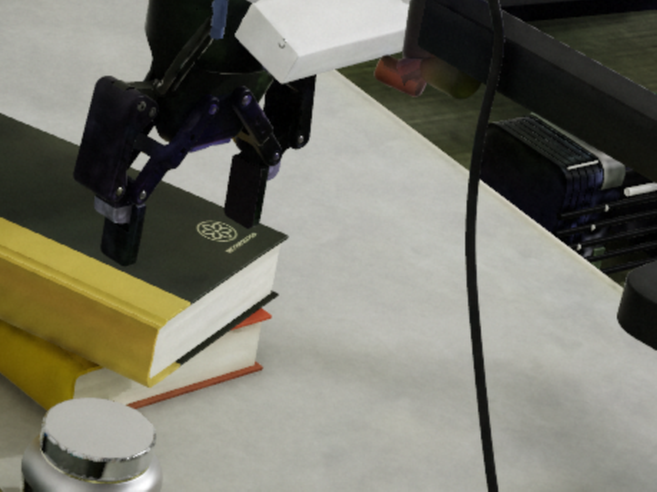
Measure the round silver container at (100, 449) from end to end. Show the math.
Physical size ≈ 6.3 cm
Edge pixels: (41, 429), (154, 448)
Size in pixels = √((154 - 41)² + (448 - 429)²) = 115 px
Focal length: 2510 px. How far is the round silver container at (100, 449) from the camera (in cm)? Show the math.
Depth = focal length · physical size / size in pixels = 2510 · 6.3 / 115 = 137.5 cm
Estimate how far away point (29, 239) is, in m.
1.522
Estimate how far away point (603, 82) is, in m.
1.003
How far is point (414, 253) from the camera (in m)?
1.792
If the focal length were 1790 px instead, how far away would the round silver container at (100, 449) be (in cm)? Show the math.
Depth = focal length · physical size / size in pixels = 1790 · 6.3 / 115 = 98.1 cm
